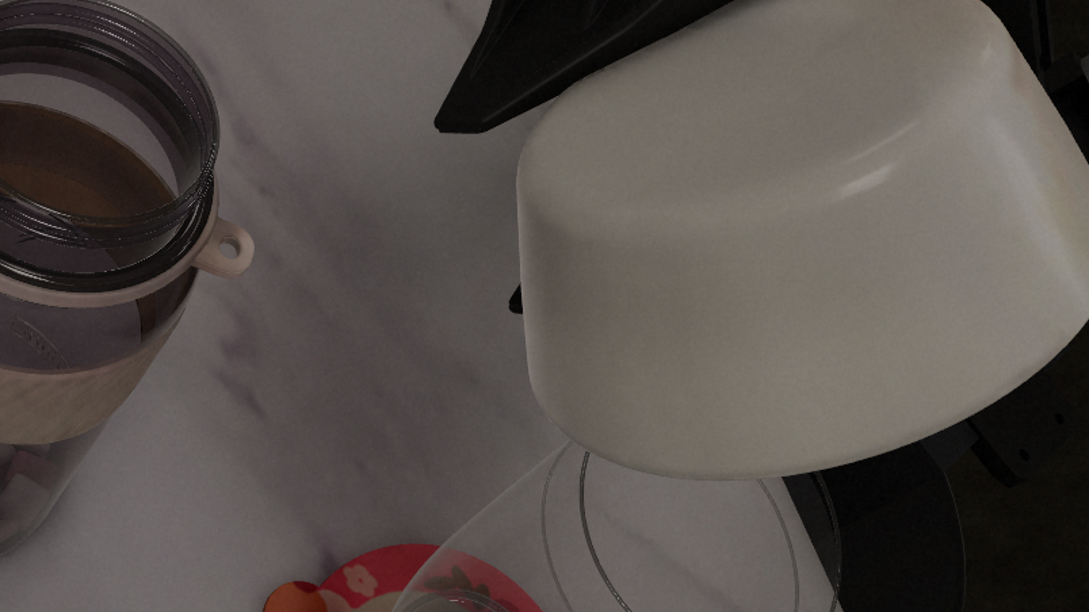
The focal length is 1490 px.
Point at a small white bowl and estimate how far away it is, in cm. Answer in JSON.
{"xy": [878, 178], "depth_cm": 24.3}
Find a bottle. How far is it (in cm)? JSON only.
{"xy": [14, 159], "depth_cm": 40.4}
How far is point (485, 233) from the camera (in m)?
0.628
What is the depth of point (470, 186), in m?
0.636
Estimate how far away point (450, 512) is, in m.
0.556
